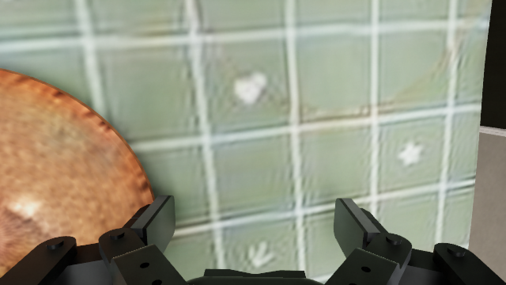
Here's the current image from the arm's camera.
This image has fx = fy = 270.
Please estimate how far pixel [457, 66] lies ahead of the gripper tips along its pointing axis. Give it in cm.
Looks like 3 centimeters.
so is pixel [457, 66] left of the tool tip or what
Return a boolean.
False
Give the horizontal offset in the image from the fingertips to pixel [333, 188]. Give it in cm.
I'd say 5 centimeters right.
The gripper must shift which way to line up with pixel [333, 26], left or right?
I'm going with right.
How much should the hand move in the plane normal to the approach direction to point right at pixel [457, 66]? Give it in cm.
Move 12 centimeters right and 8 centimeters up.
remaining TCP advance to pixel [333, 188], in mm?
15 millimeters or so.
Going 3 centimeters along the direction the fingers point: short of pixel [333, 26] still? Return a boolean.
False
